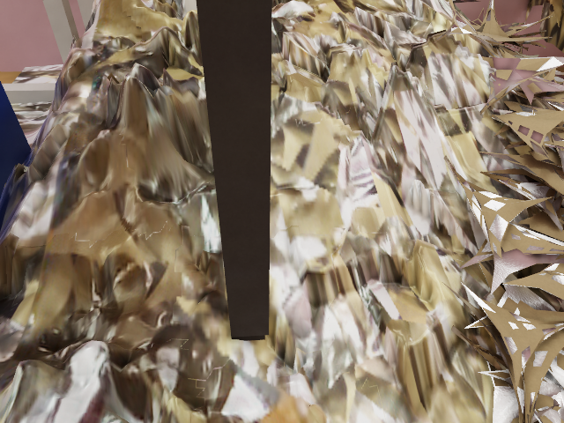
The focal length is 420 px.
In this photo, does point (x=322, y=397) lie less than 0.34 m from the point the shot was taken from? No.
In this photo, does point (x=456, y=310) lie less than 0.4 m from the point the shot was taken from? No.
In this photo, does point (x=138, y=197) lie less than 1 m from the point the shot was taken from? Yes.
In this photo, does point (x=494, y=422) lie less than 0.3 m from the point the shot was taken from? No.
In this photo, does point (x=180, y=12) lie less than 2 m from the point the shot was taken from? Yes.
In this photo, does point (x=11, y=272) lie less than 1 m from the point the shot was taken from? Yes.
Next, the distance between point (x=456, y=310) and point (x=494, y=422). (Unit: m) Roughly 0.160 m.
How much distance separates the camera from point (x=290, y=43), in m? Roughly 0.818 m.
